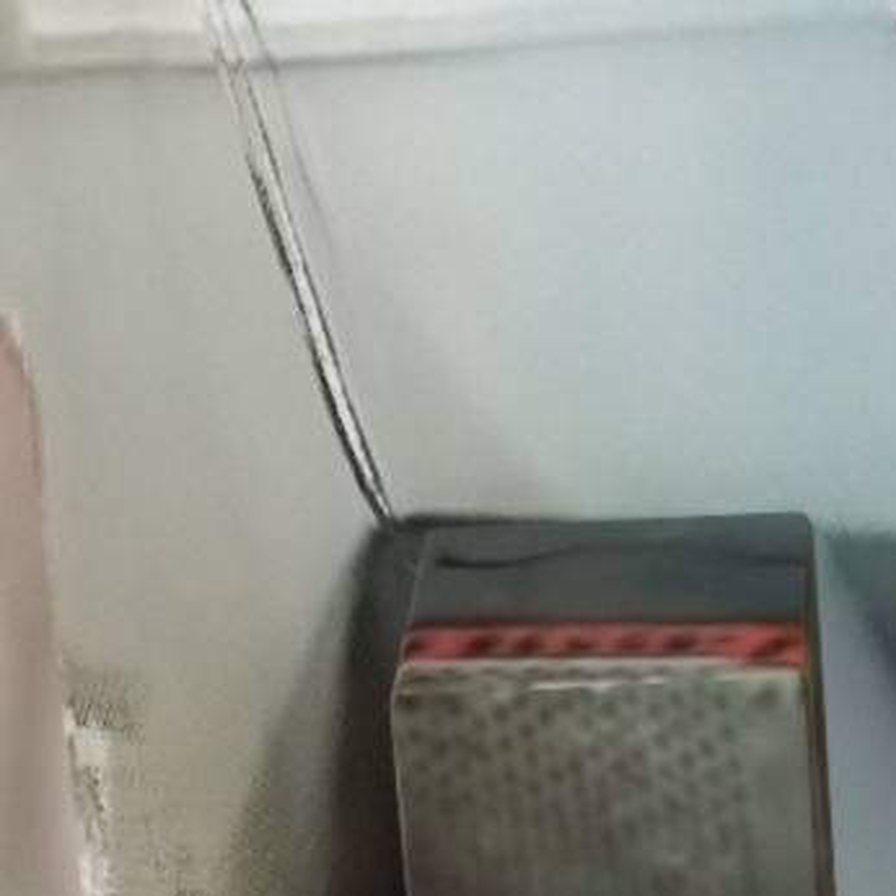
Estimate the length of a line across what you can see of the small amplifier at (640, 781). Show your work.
Actual span ≈ 20.7 cm
Edge pixels: (399, 793), (828, 772)
Span in pixels = √((828 − 399)² + (793 − 772)²) = 430 px
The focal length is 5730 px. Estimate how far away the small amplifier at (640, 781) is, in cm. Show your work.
Distance from the camera = focal length × actual span ÷ span in pixels = 5730 × 20.7 ÷ 430 = 275.8 cm
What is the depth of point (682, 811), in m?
2.73
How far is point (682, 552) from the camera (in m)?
2.86
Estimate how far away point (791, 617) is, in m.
2.77
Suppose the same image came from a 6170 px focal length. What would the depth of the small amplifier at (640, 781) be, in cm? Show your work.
Distance from the camera = focal length × actual span ÷ span in pixels = 6170 × 20.7 ÷ 430 = 297.0 cm
